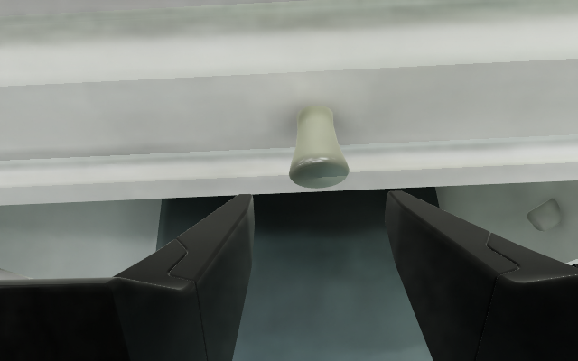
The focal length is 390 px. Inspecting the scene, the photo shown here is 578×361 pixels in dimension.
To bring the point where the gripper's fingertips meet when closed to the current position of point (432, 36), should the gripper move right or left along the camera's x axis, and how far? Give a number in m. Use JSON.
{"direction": "right", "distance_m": 0.030}

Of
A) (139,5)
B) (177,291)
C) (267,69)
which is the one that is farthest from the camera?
(267,69)

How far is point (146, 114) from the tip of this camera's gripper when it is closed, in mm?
66

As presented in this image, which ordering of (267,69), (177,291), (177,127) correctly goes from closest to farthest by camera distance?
1. (177,291)
2. (267,69)
3. (177,127)

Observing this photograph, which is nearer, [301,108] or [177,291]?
[177,291]

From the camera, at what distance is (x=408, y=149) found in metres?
0.165

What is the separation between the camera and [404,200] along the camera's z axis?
0.100 meters

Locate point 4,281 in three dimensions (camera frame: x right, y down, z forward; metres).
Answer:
(-0.029, 0.010, 0.040)

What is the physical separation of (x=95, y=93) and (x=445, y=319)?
0.372 feet

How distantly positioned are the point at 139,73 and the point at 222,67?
0.024 metres

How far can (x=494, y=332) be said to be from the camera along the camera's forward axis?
0.064 m

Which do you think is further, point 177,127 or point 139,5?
point 177,127

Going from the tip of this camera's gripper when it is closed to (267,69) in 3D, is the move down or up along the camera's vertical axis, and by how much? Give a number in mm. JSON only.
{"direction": "up", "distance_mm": 41}

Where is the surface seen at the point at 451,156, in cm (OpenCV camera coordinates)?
(7.1, -1.0, 16.8)

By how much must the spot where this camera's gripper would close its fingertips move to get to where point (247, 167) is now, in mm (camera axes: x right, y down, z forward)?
(-28, -14, 56)

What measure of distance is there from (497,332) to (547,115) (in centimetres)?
10.5

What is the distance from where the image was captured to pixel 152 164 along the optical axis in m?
0.169

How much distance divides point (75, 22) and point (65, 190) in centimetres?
10.7

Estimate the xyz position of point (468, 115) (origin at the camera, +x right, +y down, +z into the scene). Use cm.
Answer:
(6.3, -2.3, 13.5)

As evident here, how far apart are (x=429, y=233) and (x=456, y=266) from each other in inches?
0.44

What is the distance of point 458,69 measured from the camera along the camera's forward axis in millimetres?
113

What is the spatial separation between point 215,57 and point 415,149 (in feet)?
0.317

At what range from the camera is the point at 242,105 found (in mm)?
125

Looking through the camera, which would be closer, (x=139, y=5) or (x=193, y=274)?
(x=193, y=274)

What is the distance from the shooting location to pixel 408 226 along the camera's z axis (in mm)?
94

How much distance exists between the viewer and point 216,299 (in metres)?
0.073

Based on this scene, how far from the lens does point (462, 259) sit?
7.1cm
